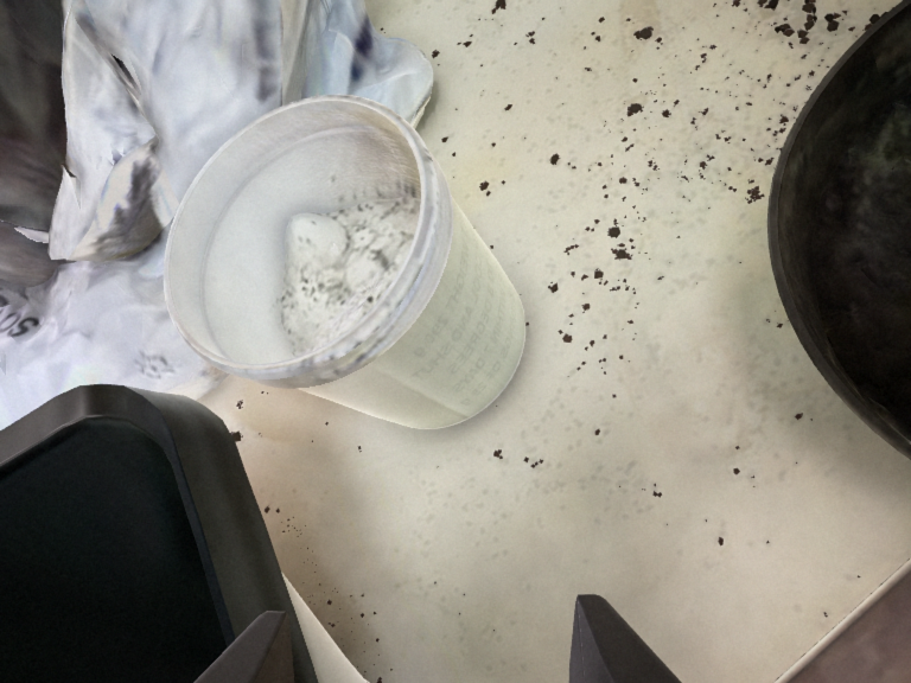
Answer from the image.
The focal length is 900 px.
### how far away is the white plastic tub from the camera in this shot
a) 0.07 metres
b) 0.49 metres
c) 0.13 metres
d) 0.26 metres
d

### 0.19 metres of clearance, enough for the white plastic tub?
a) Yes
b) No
a

